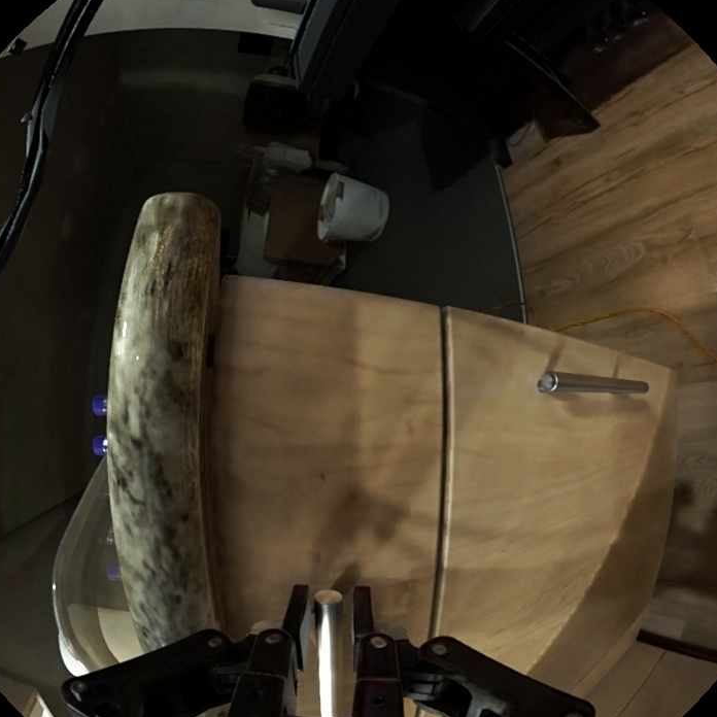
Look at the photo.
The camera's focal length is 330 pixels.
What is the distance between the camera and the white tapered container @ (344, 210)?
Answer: 67 in
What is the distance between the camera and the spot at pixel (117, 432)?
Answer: 3 in
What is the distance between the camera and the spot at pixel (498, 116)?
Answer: 38 in
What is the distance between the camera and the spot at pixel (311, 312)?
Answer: 6 in
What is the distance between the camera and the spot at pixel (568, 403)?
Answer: 9 in
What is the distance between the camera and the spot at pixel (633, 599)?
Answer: 11 in
